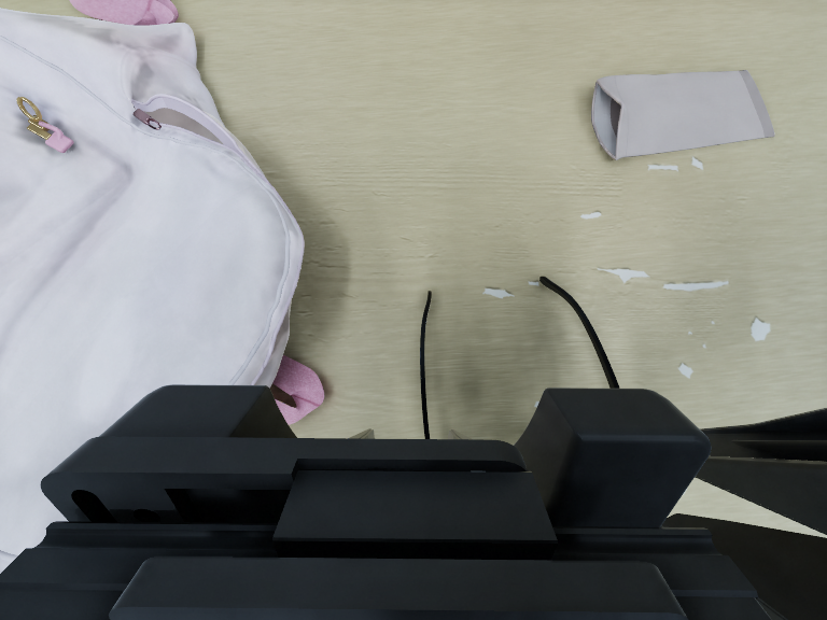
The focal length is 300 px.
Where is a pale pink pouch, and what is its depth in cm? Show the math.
Position in the image: (698, 103)
Edges: (591, 121), (761, 96)
Apparent size = sqrt((761 - 591)^2 + (121 - 96)^2) = 172 px
Physical size: about 17.8 cm
Distance from the camera = focal length * physical size / apparent size = 300 * 17.8 / 172 = 31.0 cm
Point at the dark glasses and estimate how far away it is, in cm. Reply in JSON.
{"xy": [565, 295], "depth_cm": 24.8}
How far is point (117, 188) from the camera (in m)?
0.259
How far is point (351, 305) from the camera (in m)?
0.274
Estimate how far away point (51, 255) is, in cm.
22.0
